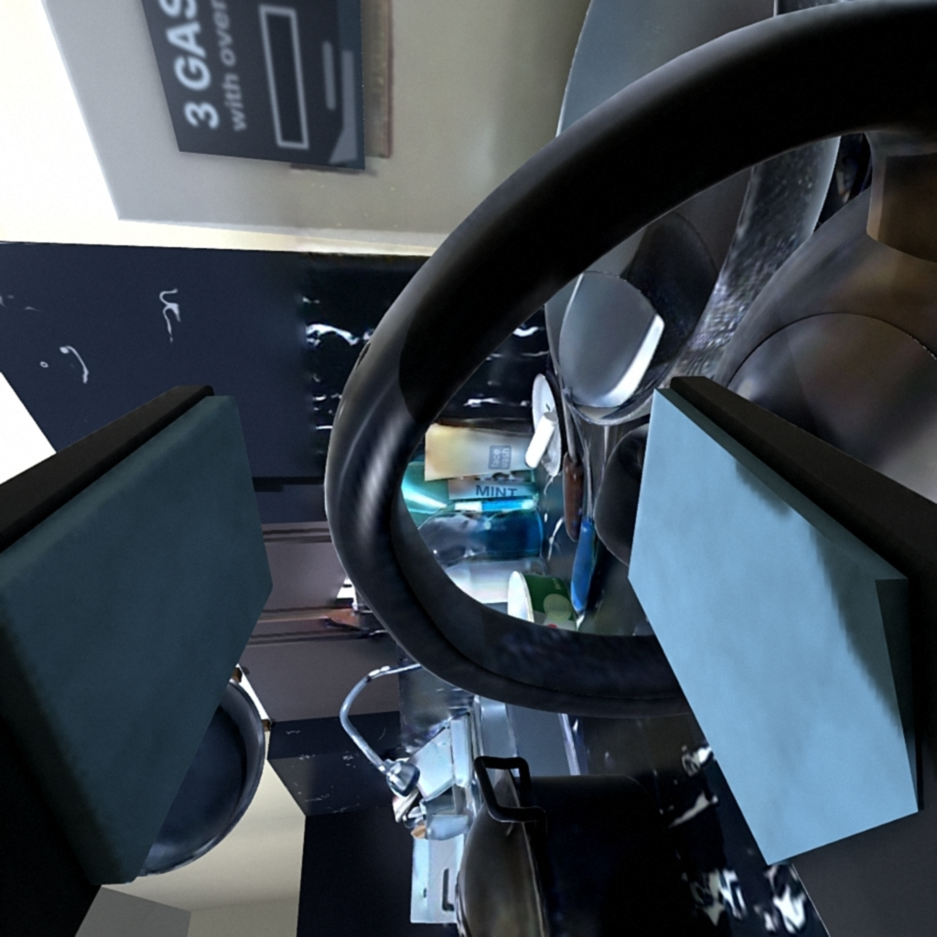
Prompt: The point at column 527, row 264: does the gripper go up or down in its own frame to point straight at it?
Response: up

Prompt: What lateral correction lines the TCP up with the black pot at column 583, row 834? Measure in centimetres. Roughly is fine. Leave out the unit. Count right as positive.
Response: 8

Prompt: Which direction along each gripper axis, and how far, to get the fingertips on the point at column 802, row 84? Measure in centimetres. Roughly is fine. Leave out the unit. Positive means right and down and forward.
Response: 4, -5, 2

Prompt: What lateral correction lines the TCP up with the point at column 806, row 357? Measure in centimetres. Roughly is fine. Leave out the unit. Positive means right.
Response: 8

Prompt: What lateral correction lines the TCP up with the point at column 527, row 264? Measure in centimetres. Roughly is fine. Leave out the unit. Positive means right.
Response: 1

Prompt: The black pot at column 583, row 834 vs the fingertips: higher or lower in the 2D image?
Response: lower

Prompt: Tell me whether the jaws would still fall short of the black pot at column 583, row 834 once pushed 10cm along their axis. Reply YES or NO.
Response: YES

